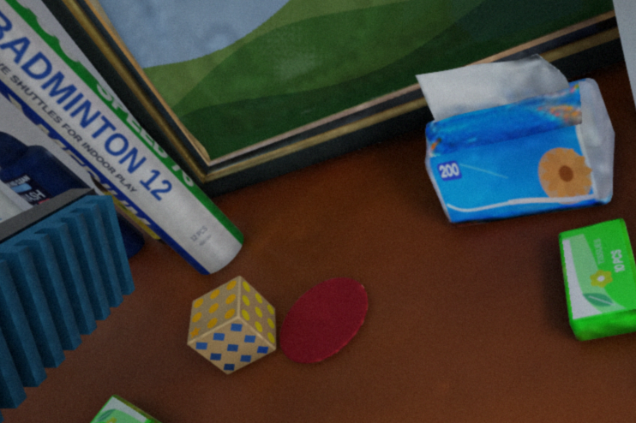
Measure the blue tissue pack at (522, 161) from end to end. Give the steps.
Real span ≈ 14.9 cm
Edge pixels: (433, 186), (614, 136)
Span in the image = √((614 - 433)² + (186 - 136)²) = 188 px
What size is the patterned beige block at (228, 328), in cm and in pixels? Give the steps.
Real span ≈ 8.3 cm
Edge pixels: (192, 348), (271, 305)
Span in the image = √((271 - 192)² + (348 - 305)²) = 90 px
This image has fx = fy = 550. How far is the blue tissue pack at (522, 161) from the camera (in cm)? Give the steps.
Distance = focal length · real span / span in the image = 550 · 14.9 / 188 = 43.6 cm
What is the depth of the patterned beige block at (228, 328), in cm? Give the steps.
Distance = focal length · real span / span in the image = 550 · 8.3 / 90 = 50.7 cm
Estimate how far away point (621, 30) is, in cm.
41.8
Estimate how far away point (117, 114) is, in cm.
52.0
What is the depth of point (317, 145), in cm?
65.4
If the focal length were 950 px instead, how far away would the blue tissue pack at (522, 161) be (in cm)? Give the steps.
Distance = focal length · real span / span in the image = 950 · 14.9 / 188 = 75.3 cm
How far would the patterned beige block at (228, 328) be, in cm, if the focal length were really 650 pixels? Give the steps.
Distance = focal length · real span / span in the image = 650 · 8.3 / 90 = 59.9 cm
